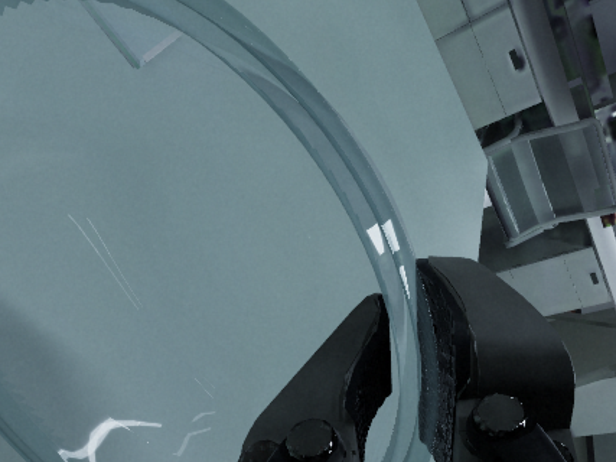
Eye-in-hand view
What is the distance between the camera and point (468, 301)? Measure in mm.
approximately 85 millimeters
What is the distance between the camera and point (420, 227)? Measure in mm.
approximately 616 millimeters
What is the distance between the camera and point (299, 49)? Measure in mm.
approximately 510 millimeters
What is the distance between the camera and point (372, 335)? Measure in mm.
approximately 106 millimeters
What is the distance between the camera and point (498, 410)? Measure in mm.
approximately 71 millimeters
